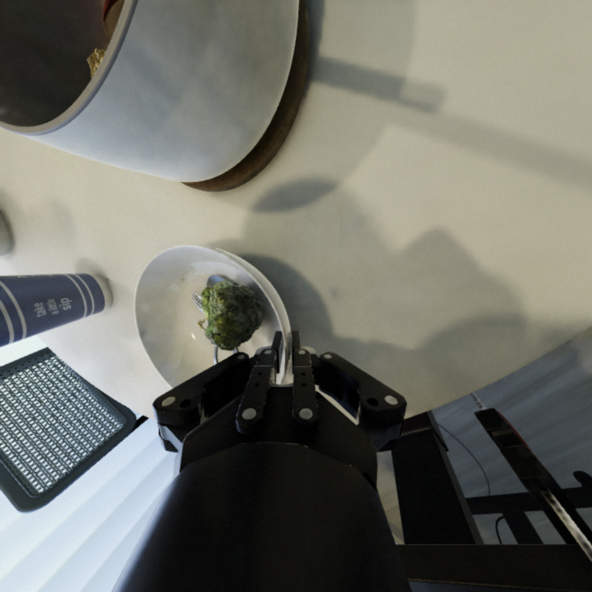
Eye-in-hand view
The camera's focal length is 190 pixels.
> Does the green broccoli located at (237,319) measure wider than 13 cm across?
No.
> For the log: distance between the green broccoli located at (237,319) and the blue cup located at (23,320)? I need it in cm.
Around 26.3 cm.
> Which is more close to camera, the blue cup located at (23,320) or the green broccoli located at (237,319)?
The green broccoli.
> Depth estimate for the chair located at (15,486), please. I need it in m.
Around 0.498 m.
